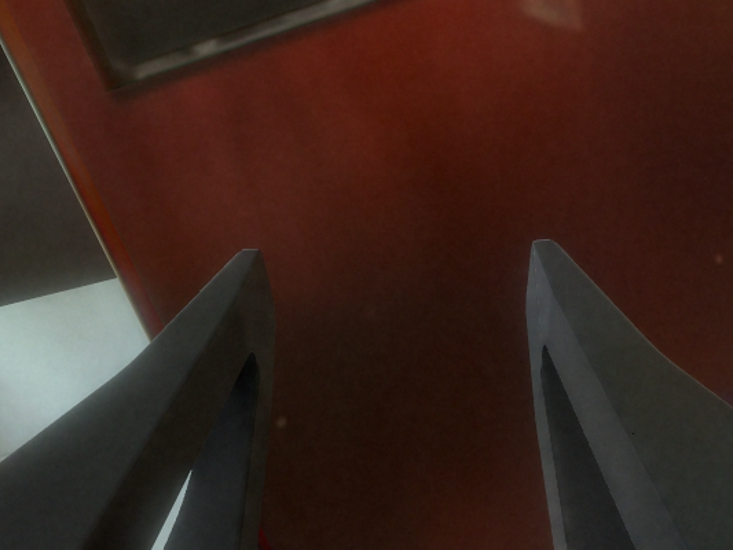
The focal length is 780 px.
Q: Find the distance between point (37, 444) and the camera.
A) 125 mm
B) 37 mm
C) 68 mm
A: C
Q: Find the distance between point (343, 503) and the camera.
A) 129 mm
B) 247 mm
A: B
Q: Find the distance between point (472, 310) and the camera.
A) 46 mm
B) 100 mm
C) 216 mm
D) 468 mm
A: C
